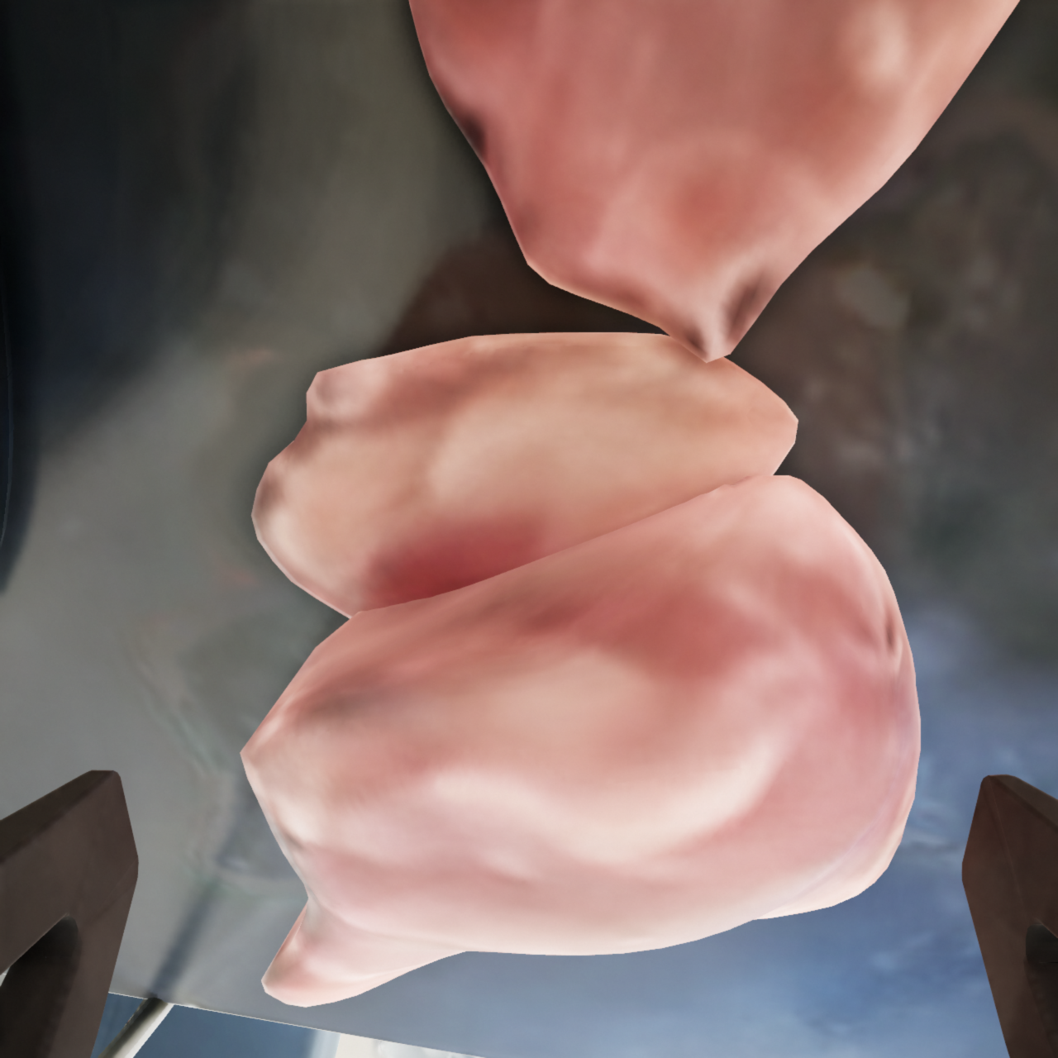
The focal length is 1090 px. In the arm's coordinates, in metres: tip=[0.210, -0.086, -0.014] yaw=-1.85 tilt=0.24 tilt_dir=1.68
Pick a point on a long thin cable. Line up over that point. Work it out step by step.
Long thin cable: pixel (128, 1040)
Spot straight below the gripper: (609, 606)
Error right in the picture ≈ -0.090 m
Error up in the picture ≈ -0.112 m
Picture right, in the arm's axes = (cos(yaw), sin(yaw)) = (cos(-1.85), sin(-1.85)) = (-0.276, -0.961)
Picture up, in the arm's axes = (-sin(yaw), cos(yaw)) = (0.961, -0.276)
Move = error right · picture right + error up · picture up = -0.090 · (-0.276, -0.961) + (-0.112) · (0.961, -0.276) = (-0.083, 0.117) m
Goal = tip + move = (0.210, -0.086) + (-0.083, 0.117) = (0.127, 0.031) m
Distance to move = √((-0.083)² + 0.117²) = 0.143 m
Lined up already (within 0.02 m)? 0.143 ≥ 0.02, so no
